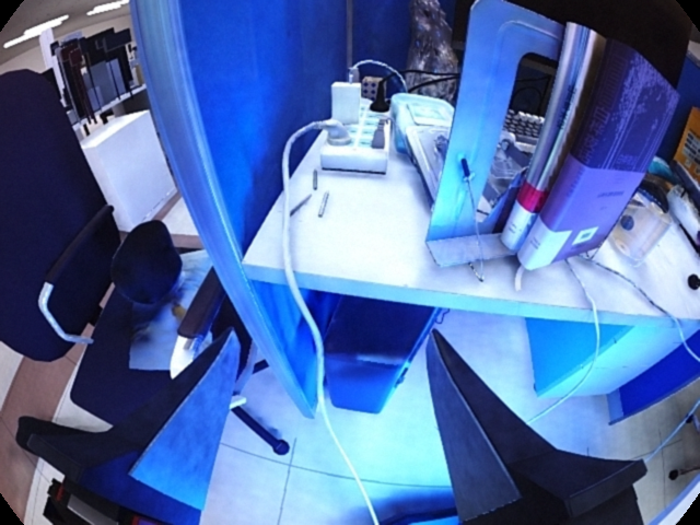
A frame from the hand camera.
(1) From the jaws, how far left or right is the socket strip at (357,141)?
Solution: right by 0.6 inches
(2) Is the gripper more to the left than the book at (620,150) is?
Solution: yes
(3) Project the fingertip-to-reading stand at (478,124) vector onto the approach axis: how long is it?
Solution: 5.1 inches
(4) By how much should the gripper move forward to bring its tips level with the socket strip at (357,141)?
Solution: 13.6 inches
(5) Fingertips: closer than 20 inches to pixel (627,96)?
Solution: yes
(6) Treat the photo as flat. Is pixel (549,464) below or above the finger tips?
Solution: below
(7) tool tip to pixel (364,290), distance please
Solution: 6.6 inches
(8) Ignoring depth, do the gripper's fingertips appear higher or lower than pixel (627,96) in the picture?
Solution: lower
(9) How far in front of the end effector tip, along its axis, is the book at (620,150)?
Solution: 3.8 inches
